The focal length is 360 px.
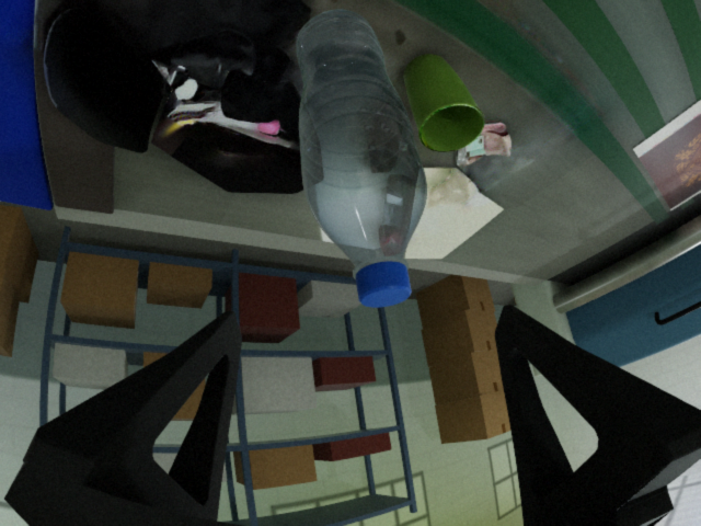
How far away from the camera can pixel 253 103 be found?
1.246ft

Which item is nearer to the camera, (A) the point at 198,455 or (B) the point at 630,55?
(A) the point at 198,455

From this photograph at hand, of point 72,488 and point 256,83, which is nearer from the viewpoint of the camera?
point 72,488

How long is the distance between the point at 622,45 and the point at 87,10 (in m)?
0.622

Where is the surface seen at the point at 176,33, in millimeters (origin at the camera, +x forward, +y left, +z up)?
(264, 163, 215)

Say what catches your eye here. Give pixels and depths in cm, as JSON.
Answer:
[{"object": "clear water bottle", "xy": [363, 210], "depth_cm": 20.0}, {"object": "green cup", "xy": [443, 122], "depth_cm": 38.6}]

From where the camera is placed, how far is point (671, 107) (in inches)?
16.86

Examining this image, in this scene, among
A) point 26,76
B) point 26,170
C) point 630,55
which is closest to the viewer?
point 26,76

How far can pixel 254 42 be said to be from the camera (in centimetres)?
31.3

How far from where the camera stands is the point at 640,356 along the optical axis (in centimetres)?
102.6

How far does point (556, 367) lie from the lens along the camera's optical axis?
7.7cm

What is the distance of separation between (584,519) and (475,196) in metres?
0.633

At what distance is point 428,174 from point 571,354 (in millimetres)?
517

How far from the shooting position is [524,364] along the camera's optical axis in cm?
10.2

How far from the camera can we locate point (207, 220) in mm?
602

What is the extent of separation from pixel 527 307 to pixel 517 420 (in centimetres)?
134.0

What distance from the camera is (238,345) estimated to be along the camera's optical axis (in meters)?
0.118

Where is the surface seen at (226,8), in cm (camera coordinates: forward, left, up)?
(26.5, 11.6, 23.7)
